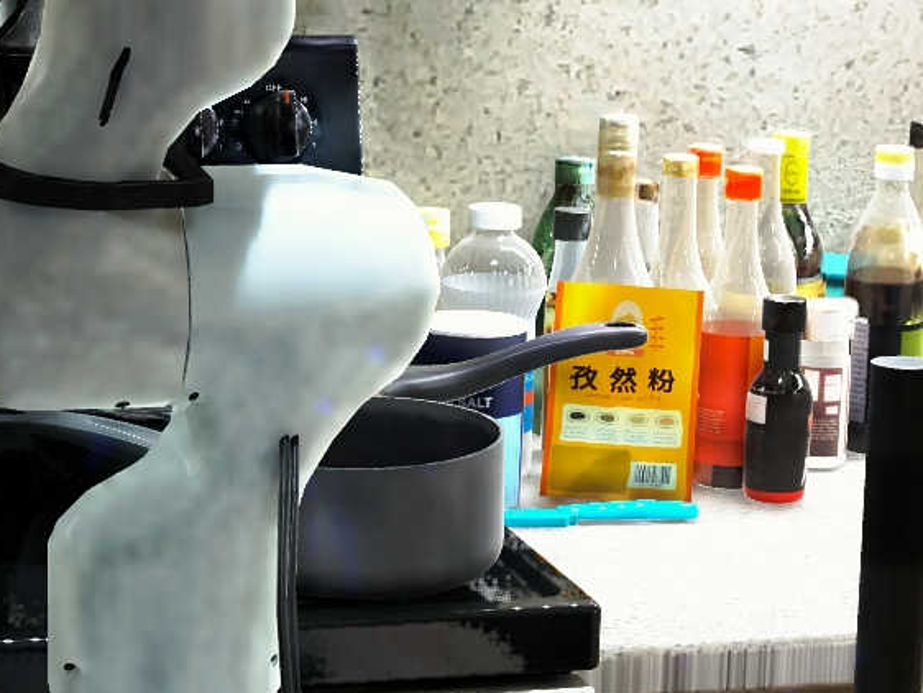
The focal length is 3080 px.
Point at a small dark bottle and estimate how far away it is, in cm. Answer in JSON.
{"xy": [789, 454], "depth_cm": 232.5}
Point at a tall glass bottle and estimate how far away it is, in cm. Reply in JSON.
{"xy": [616, 202], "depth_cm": 233.8}
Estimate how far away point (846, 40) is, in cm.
258.2
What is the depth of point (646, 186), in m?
2.49
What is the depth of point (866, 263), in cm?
246.4
